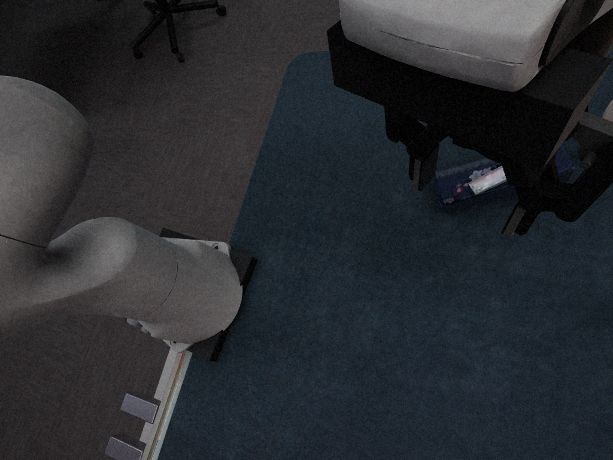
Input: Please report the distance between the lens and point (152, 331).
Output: Approximately 49.7 centimeters.
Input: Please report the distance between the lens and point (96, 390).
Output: Approximately 150.0 centimeters.
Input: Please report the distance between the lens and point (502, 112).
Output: Approximately 11.3 centimeters.
